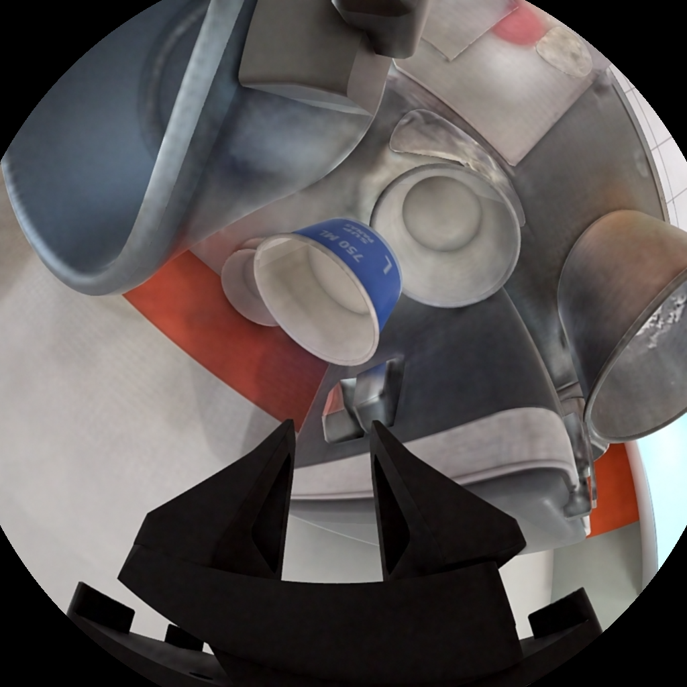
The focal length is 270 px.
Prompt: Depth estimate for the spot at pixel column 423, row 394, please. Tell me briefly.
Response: 8.0 in from the camera.

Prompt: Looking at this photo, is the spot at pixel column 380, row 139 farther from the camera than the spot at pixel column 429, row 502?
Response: Yes

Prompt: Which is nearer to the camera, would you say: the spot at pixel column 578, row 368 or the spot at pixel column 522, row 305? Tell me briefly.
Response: The spot at pixel column 578, row 368 is the nearer one.

